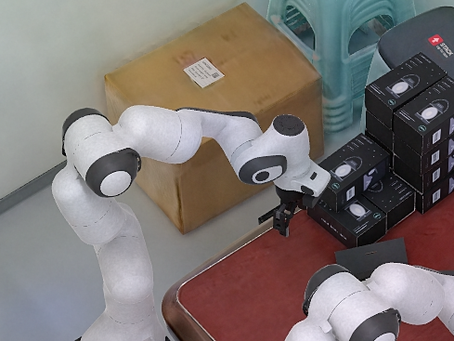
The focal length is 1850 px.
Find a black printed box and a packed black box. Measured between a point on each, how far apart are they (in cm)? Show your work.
Black printed box: at (367, 163), depth ≈ 450.4 cm
Packed black box: at (346, 225), depth ≈ 447.4 cm
Gap in the image plane ≈ 15.6 cm
Depth gap = 450.4 - 447.4 = 3.0 cm
Distance = sqrt(gap in the image plane^2 + depth gap^2) = sqrt(15.6^2 + 3.0^2) = 15.9 cm
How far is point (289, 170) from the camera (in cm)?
410.2
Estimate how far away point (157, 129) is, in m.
3.833
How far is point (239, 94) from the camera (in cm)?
545.7
